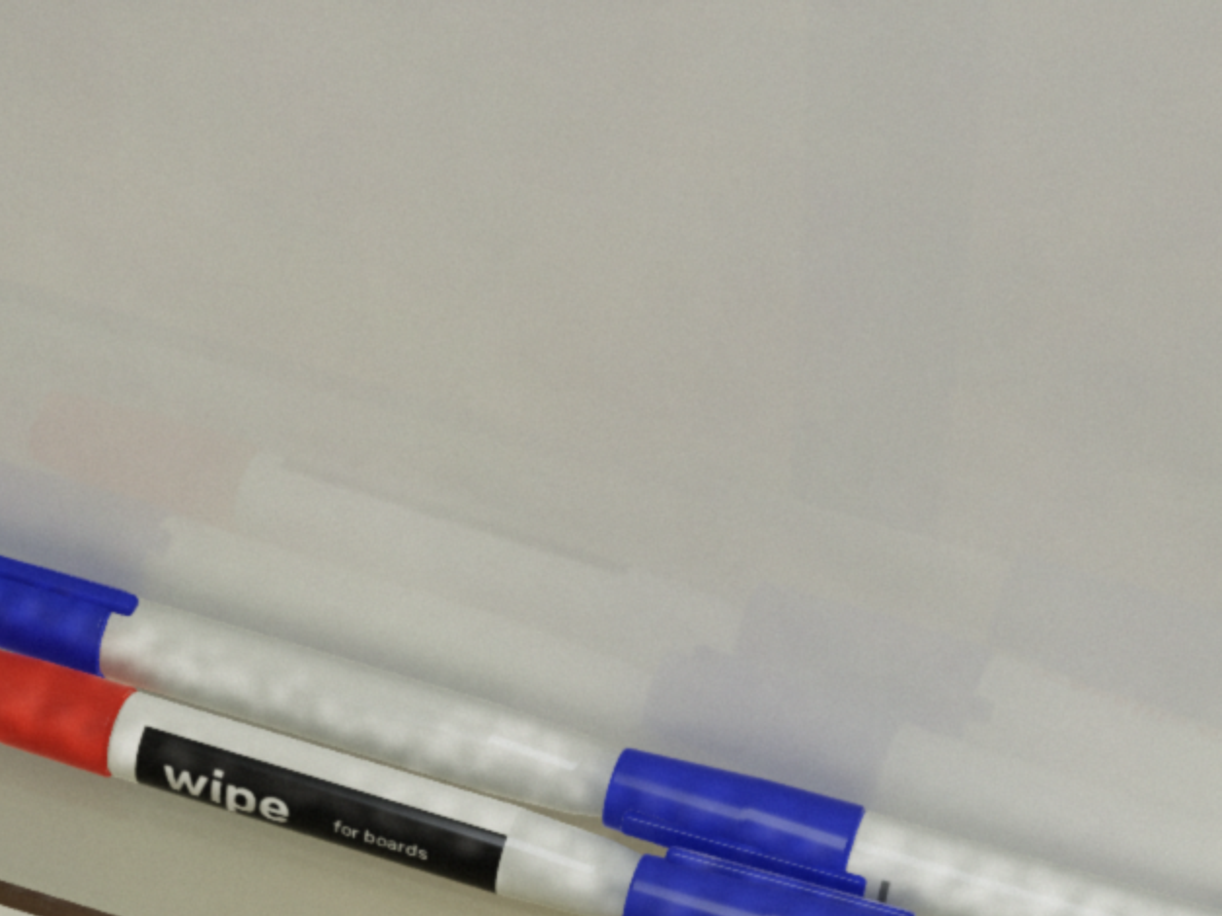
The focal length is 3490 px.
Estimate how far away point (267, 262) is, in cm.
54.6
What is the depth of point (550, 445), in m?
0.555
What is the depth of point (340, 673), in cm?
62.3
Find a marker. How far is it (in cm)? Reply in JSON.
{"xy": [451, 850], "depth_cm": 60.4}
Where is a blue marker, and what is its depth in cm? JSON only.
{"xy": [429, 737], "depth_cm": 61.6}
